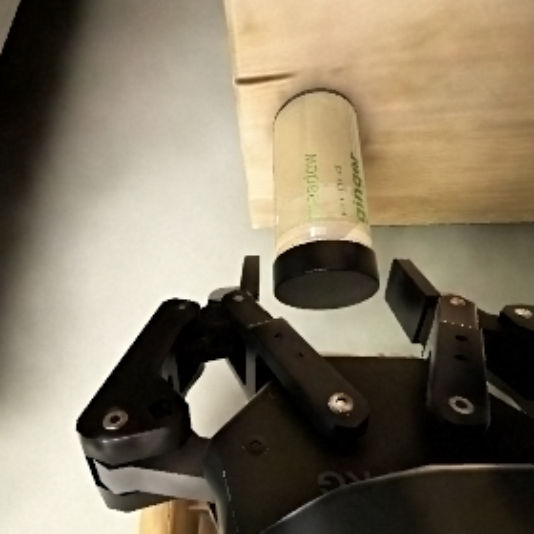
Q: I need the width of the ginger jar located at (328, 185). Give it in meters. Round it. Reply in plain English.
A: Measured across, the ginger jar located at (328, 185) comes to 0.04 m.
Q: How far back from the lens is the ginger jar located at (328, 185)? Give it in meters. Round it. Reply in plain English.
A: The ginger jar located at (328, 185) has a depth from the camera of 0.16 m.
